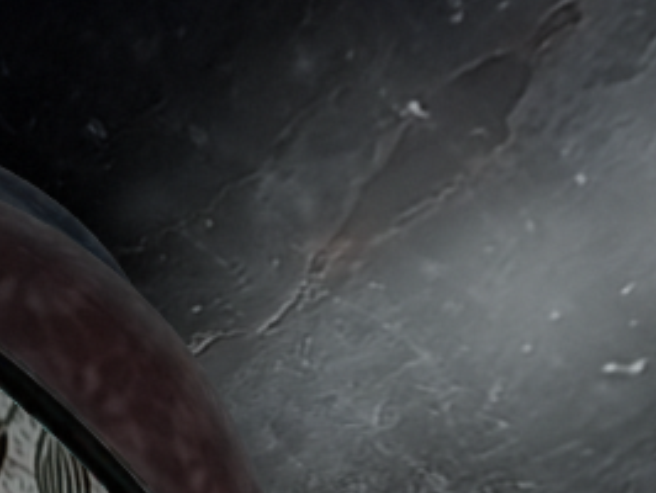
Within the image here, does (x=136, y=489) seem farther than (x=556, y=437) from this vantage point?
No

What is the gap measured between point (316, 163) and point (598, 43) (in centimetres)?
5.9

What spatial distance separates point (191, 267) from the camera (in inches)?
7.98

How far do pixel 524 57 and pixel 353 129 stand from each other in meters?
0.036

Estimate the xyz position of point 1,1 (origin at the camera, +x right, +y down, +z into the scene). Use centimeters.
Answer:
(-6.7, -5.0, 18.4)

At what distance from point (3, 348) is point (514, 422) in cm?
15.2

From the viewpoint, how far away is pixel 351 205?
189 mm

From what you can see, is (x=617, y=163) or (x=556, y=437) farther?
(x=556, y=437)

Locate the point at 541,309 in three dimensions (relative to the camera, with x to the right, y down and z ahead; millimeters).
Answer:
(44, 13, 191)

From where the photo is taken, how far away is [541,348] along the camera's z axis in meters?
0.195

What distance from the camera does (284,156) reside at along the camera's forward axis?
187 millimetres

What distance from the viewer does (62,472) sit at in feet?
0.455

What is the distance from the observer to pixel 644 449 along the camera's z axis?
0.201 m

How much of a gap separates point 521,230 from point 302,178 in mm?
46

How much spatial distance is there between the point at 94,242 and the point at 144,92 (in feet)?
0.127

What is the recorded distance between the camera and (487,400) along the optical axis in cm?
20.3

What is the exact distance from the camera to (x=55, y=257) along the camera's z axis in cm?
8.9

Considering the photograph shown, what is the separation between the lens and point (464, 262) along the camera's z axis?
19.0 centimetres

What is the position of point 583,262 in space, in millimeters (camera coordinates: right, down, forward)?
(52, 3, 185)

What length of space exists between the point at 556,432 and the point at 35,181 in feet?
0.418

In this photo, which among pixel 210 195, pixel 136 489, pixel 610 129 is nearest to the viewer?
pixel 136 489

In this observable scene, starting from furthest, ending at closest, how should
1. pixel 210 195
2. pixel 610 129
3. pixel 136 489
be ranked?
1. pixel 210 195
2. pixel 610 129
3. pixel 136 489

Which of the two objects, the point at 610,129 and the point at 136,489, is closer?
the point at 136,489
